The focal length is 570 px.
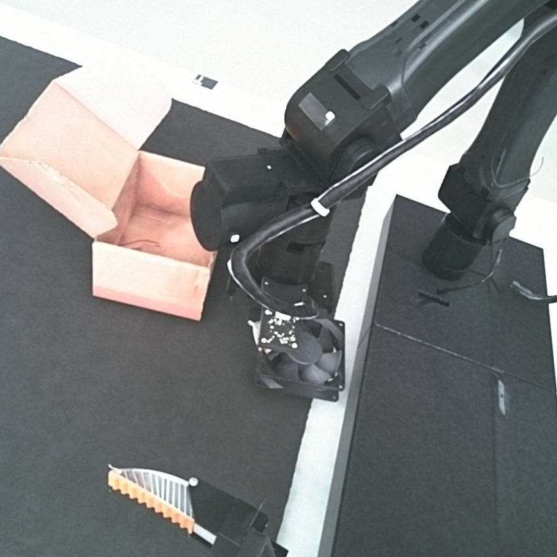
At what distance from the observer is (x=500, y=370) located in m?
0.656

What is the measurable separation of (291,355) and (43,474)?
0.261 m

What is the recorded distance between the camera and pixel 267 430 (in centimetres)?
58.0

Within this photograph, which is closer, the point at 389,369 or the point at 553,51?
the point at 553,51

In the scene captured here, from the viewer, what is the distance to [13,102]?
0.840 m

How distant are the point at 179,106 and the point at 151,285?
0.439m

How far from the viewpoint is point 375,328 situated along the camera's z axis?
25.69 inches

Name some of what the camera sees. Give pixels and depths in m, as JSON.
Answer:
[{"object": "open cardboard box", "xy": [155, 260], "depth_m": 0.585}, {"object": "black cooling fan", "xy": [314, 356], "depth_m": 0.605}]

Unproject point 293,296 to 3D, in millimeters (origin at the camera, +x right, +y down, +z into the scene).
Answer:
(13, 16, 508)

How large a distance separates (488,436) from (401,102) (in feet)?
1.190

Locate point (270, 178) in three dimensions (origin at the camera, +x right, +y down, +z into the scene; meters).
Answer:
(-0.006, -0.076, 0.433)

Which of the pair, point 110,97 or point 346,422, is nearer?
point 346,422

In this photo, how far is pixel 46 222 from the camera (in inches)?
27.40

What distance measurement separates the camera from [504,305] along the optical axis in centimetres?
73.3

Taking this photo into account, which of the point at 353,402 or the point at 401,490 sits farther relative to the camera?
the point at 353,402

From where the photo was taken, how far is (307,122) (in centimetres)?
43.0

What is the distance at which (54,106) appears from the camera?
614 millimetres

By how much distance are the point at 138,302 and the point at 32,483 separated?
0.218m
